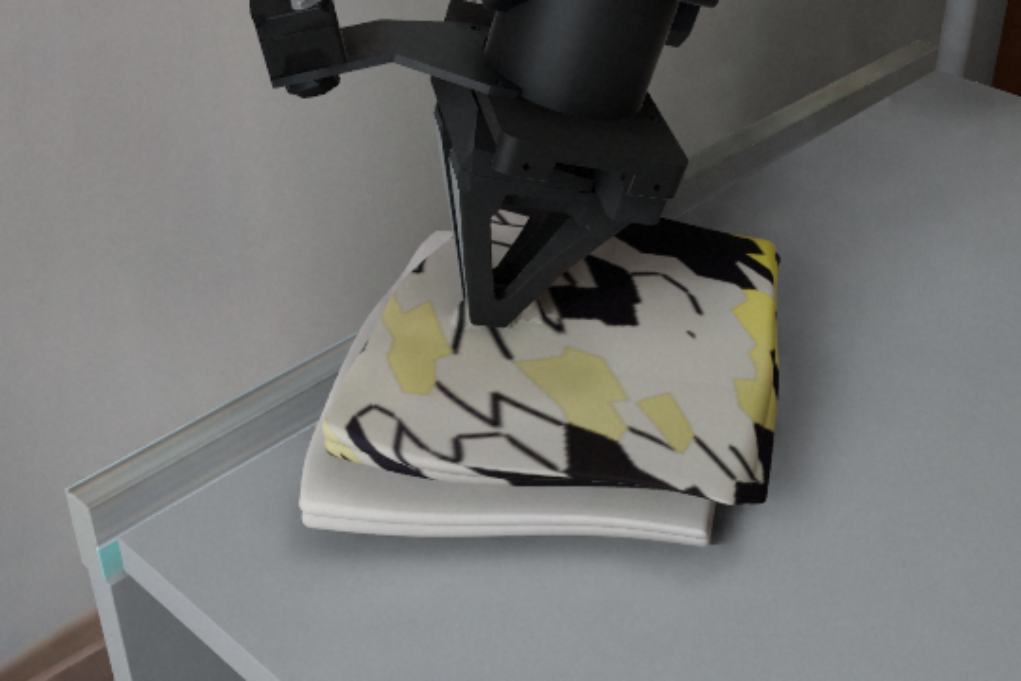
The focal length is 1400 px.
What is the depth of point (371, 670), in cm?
44.8
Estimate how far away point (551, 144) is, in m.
0.43
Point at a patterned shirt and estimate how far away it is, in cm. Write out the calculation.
Position in the image: (702, 381)
Opposite edges: (370, 336), (778, 367)
Size in pixels = √((778 - 370)² + (367 - 336)²) = 409 px
Real size ≈ 15.3 cm
Depth = focal length × real size / size in pixels = 1400 × 15.3 / 409 = 52.4 cm
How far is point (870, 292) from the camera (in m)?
0.65
